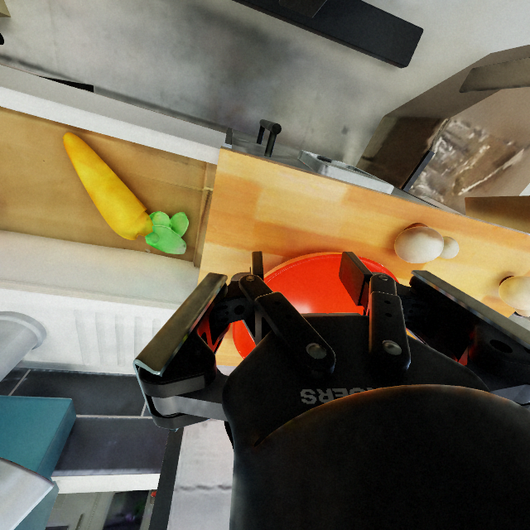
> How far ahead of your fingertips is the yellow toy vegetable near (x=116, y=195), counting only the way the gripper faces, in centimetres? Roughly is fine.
It's 10 centimetres.
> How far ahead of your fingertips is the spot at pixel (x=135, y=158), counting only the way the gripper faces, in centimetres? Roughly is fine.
It's 12 centimetres.
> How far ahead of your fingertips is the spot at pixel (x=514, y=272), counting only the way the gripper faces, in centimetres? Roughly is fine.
It's 7 centimetres.
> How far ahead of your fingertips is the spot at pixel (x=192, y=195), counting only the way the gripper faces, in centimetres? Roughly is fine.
It's 13 centimetres.
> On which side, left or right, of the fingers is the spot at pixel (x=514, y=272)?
Right for the spot at pixel (x=514, y=272).
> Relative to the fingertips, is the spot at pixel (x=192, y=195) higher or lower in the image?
The spot at pixel (x=192, y=195) is higher in the image.
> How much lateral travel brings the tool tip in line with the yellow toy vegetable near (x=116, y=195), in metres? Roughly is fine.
0.17 metres left, roughly.
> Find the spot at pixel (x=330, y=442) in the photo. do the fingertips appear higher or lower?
The fingertips are higher in the photo.
